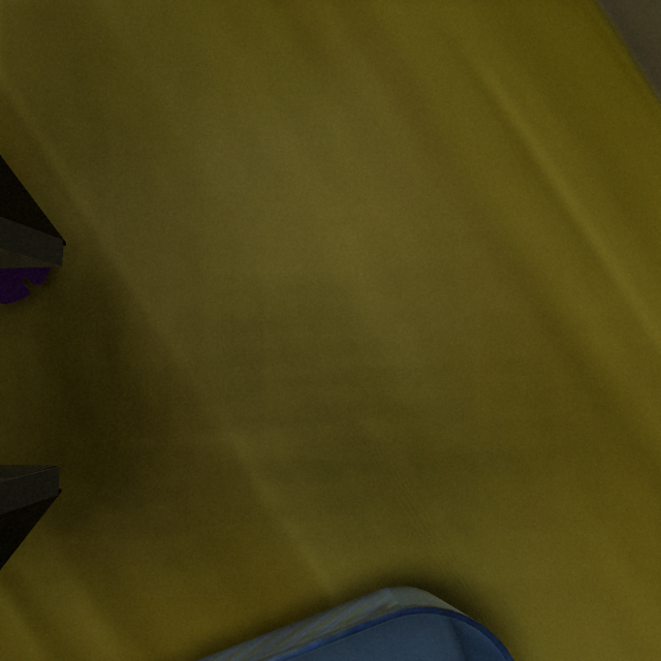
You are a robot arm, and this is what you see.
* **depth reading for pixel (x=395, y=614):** 17.3 centimeters
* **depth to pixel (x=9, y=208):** 13.6 centimeters
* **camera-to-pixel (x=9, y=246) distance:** 13.5 centimeters
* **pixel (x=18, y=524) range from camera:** 13.8 centimeters
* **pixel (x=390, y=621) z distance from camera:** 21.1 centimeters
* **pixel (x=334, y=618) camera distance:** 19.3 centimeters
